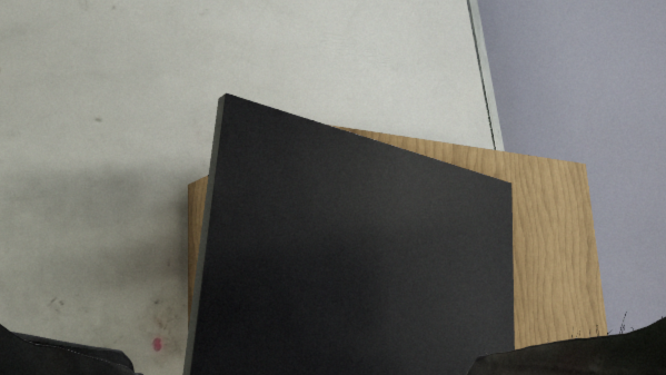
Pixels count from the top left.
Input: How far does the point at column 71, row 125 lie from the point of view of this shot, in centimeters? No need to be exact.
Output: 23 cm
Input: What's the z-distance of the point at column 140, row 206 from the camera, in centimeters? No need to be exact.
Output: 24 cm
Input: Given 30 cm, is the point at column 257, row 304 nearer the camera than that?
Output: Yes
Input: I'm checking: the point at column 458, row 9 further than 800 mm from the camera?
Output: No
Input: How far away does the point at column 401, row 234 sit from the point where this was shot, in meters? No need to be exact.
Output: 0.17 m
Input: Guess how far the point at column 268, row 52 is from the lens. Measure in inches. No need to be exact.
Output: 12 in
